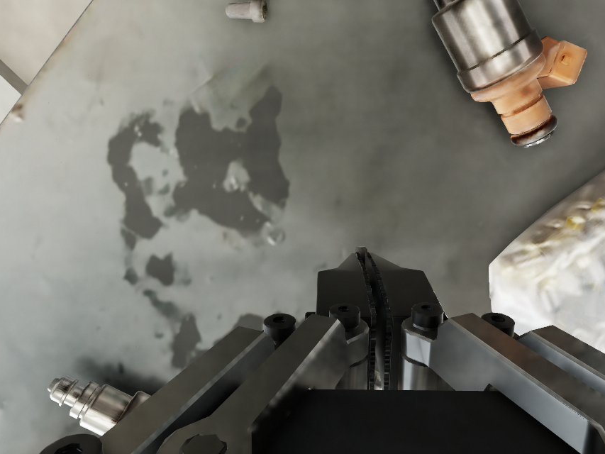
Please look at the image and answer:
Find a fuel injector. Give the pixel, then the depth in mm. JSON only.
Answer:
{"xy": [495, 31], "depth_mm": 127}

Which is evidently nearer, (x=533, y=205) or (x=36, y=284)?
(x=533, y=205)

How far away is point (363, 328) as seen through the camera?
0.308ft

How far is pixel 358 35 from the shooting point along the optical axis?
5.99 inches

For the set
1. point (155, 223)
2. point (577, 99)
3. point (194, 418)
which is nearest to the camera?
point (194, 418)

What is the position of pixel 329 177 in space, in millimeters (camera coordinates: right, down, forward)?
(10, -17, 166)

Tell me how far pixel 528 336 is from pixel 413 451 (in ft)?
0.100

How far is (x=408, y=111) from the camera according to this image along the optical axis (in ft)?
0.517

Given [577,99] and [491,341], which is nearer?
[491,341]

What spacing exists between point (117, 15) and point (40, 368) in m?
0.139

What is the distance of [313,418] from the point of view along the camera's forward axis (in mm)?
68

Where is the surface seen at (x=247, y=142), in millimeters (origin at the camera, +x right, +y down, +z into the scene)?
(-19, -29, 164)

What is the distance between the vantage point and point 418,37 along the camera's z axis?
0.495 ft

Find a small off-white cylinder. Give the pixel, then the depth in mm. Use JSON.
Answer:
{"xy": [250, 8], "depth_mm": 147}

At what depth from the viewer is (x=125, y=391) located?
197mm

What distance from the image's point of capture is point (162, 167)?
0.169 m

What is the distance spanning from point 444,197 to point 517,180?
0.026 metres

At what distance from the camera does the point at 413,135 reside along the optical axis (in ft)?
0.524

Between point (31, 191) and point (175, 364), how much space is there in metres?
0.083
